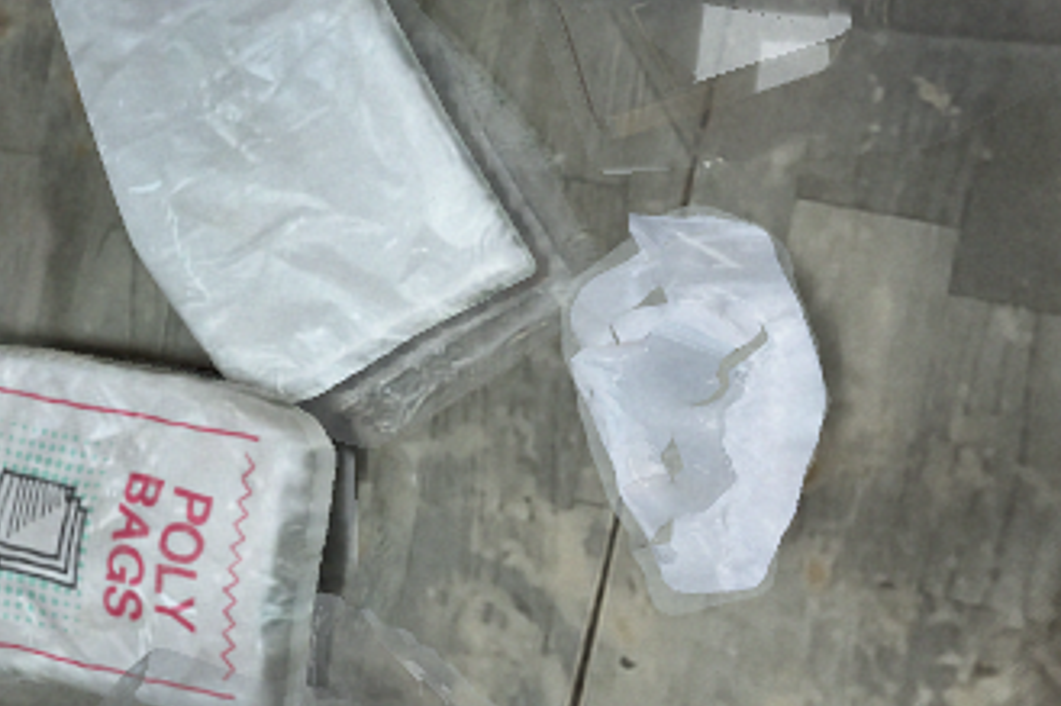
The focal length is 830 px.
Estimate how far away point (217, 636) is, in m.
0.402
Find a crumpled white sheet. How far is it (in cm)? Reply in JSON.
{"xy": [727, 401], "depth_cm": 31.4}
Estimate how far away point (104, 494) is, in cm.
41.0
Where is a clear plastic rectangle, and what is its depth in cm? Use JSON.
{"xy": [727, 4], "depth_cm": 37.0}
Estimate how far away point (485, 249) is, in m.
0.405
